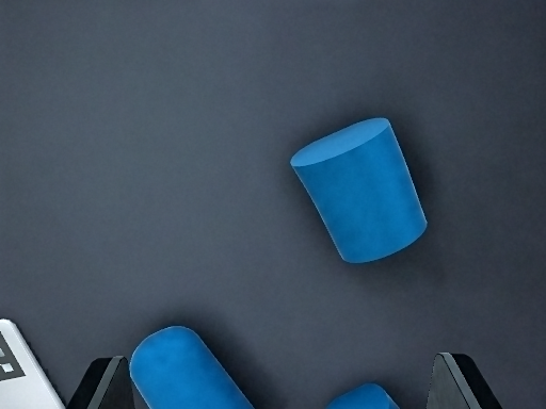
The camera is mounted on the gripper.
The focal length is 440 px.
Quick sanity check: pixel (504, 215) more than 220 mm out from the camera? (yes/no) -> No
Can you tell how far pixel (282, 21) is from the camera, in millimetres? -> Roughly 119 mm
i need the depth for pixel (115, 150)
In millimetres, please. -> Roughly 134 mm
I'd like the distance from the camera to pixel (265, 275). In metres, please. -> Roughly 0.149 m
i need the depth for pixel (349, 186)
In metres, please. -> Roughly 0.114 m
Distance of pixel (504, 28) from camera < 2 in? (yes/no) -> No
